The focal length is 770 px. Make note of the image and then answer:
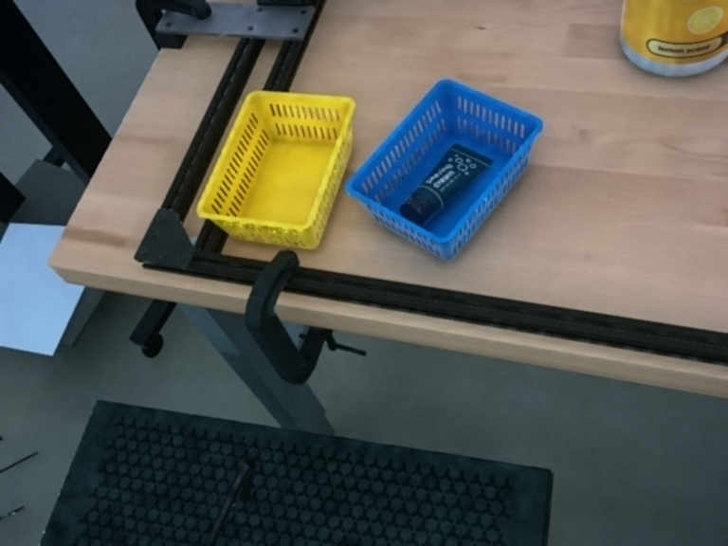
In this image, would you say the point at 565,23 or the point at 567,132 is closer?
the point at 567,132

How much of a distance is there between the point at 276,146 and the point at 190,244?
0.478 feet

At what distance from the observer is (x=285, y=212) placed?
0.755 meters

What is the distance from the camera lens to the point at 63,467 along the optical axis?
1583 millimetres

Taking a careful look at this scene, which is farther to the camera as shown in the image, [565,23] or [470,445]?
[470,445]

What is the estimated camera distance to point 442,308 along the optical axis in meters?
0.649

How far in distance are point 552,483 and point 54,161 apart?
5.066 feet

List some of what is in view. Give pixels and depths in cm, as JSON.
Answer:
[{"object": "dark green tube", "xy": [458, 163], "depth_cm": 73.2}, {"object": "blue tray", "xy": [461, 222], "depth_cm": 64.2}, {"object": "yellow tray", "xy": [311, 170], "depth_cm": 77.7}]

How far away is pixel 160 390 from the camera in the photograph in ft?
5.356

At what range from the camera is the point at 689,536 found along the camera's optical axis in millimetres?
1300

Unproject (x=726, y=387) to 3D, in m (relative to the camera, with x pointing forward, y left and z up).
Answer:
(0.605, -0.285, -0.090)

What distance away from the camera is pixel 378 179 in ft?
2.334

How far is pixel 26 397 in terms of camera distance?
1.686 meters

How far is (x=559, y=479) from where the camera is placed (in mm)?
1387

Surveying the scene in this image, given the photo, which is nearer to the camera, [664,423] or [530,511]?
[530,511]

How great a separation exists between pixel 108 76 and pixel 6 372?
0.900 meters

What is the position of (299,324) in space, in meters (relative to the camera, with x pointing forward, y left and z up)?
(1.272, 0.107, -0.085)

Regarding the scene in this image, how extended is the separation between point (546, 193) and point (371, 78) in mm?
242
